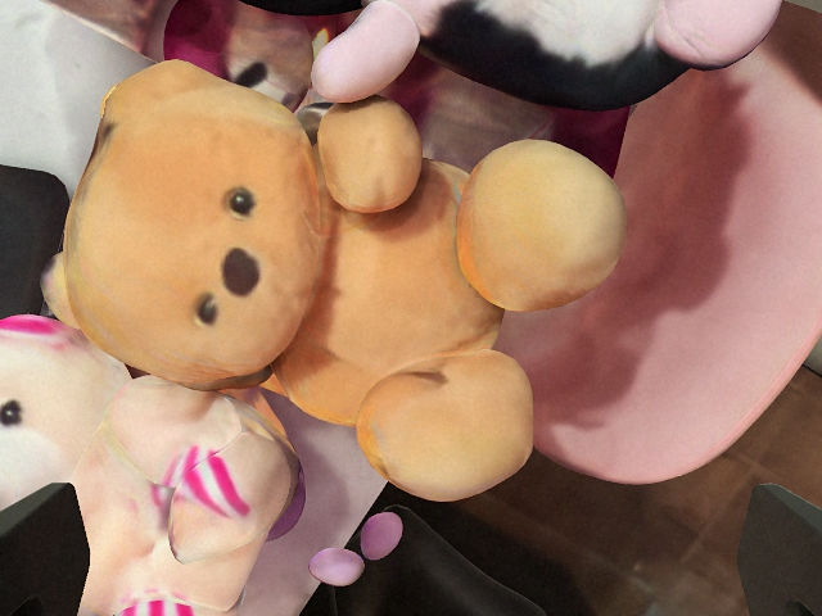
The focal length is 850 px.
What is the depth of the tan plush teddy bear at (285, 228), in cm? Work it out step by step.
Real size ≈ 18.8 cm
Edges: (93, 141), (500, 326)
Size in the image = √((500 - 93)² + (326 - 141)²) = 447 px
Distance from the camera = focal length × real size / size in the image = 850 × 18.8 / 447 = 35.7 cm
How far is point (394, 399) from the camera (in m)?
0.36
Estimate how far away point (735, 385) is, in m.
0.52
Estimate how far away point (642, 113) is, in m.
0.73
